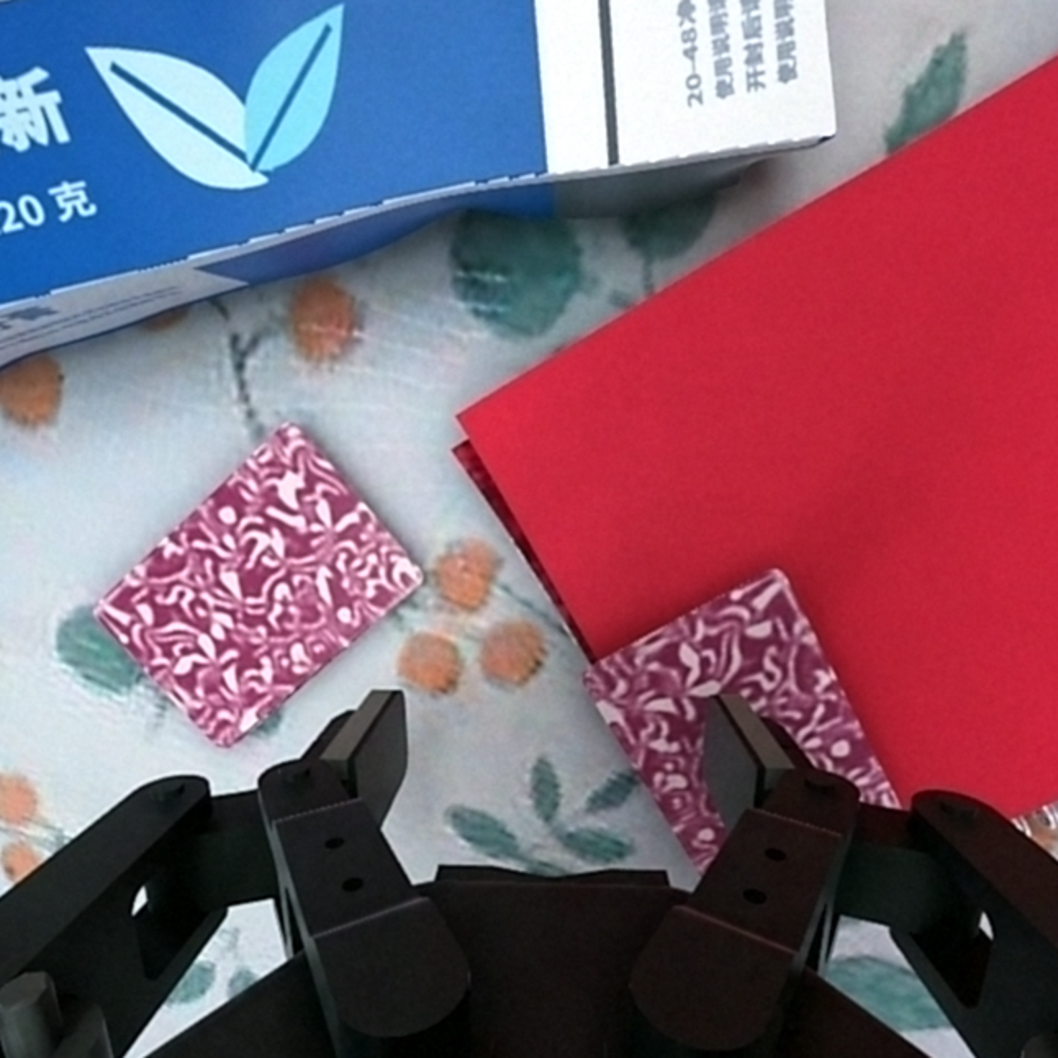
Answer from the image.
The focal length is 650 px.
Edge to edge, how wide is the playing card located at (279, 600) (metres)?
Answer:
0.057 m
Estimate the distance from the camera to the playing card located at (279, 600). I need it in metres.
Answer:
0.189 m
